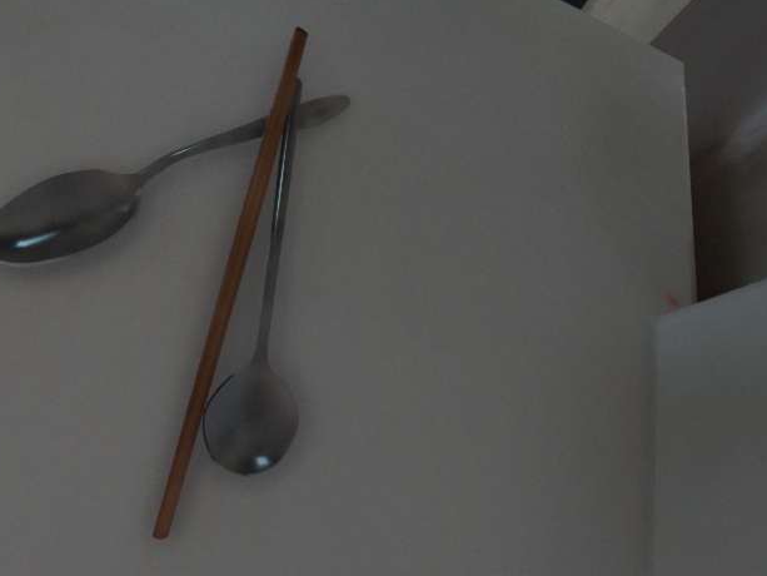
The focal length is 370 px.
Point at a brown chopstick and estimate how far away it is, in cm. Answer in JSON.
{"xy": [222, 311], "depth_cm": 13.8}
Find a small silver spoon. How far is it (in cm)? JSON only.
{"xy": [249, 401], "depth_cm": 13.3}
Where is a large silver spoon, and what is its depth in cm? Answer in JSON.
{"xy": [94, 200], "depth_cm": 15.3}
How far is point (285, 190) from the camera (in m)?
0.166
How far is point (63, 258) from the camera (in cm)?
13.5
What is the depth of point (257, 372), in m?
0.134
